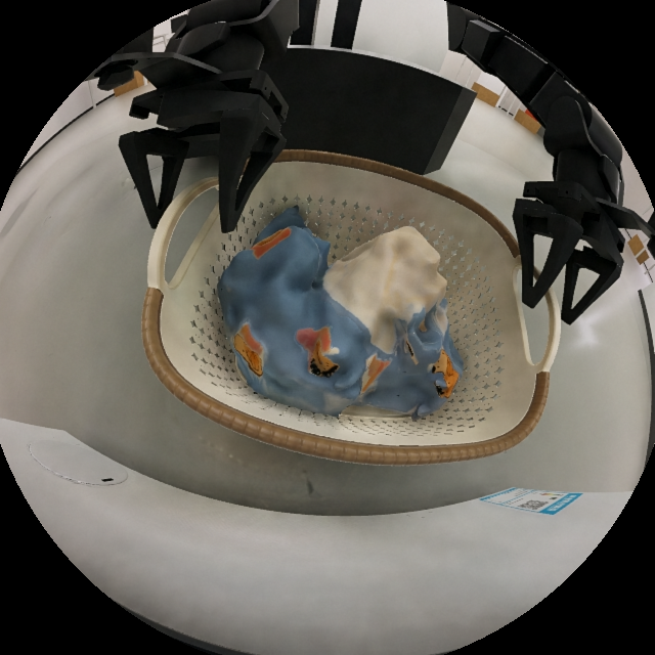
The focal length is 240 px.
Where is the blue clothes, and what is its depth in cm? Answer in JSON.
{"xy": [271, 323], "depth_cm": 18.4}
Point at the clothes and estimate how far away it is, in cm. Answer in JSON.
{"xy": [403, 278], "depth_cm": 17.6}
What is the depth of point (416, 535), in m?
0.126
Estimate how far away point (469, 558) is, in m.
0.077
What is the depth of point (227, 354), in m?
0.229
